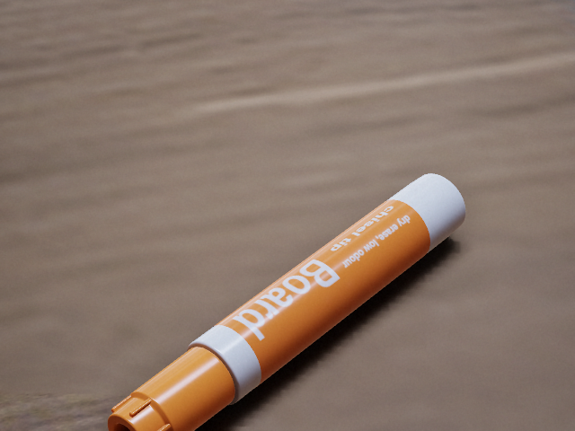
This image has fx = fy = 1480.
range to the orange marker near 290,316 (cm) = 36.7
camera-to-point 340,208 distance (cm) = 42.8
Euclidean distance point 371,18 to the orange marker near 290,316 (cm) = 17.4
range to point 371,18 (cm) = 51.1
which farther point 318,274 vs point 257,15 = point 257,15
